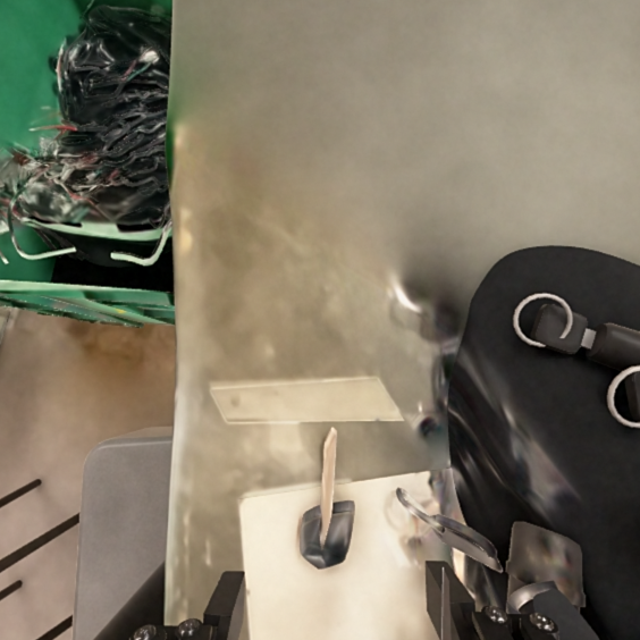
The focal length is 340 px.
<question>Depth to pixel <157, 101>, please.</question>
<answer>0.608 m</answer>
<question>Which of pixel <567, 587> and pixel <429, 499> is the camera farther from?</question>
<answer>Pixel <429, 499></answer>
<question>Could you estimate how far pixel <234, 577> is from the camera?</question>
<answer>0.113 m</answer>
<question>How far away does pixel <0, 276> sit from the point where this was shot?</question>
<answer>0.549 m</answer>
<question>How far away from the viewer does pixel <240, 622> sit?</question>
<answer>0.109 m</answer>
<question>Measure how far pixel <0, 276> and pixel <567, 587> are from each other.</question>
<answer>0.764 m</answer>
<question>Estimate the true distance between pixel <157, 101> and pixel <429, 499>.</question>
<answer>0.746 m</answer>
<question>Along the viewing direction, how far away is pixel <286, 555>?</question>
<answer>0.167 m</answer>
